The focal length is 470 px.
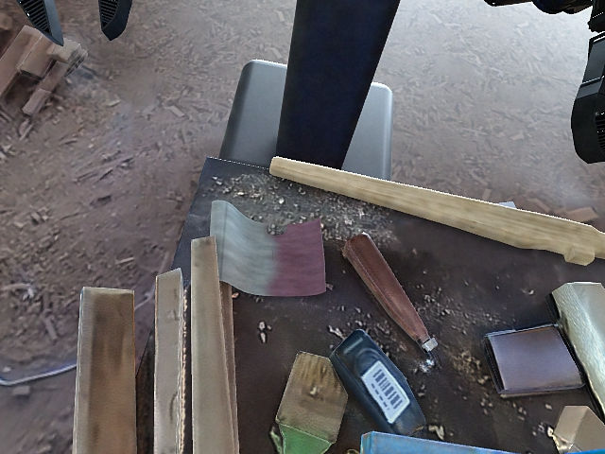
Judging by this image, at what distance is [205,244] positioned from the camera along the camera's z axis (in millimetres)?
458

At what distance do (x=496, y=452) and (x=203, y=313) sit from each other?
0.879ft

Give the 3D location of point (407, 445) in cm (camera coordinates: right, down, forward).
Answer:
(5.2, 10.8, 23.1)

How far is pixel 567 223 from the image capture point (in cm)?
59.1

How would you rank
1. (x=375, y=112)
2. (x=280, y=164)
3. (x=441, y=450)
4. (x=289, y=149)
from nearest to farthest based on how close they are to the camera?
(x=441, y=450) < (x=280, y=164) < (x=289, y=149) < (x=375, y=112)

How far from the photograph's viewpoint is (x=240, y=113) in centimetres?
130.0

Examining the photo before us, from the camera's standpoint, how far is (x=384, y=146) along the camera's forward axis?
1.314 meters

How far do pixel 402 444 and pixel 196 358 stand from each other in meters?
0.223

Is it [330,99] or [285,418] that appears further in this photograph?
[330,99]

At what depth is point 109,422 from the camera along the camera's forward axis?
0.405 meters

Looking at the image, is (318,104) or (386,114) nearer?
(318,104)

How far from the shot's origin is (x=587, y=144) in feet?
1.514

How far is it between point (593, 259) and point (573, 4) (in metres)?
0.396

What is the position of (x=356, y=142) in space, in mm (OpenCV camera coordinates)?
(151, -234, 1303)

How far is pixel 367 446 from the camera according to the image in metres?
0.234

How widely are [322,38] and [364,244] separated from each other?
51.0 cm

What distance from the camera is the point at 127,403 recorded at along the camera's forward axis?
0.421 metres
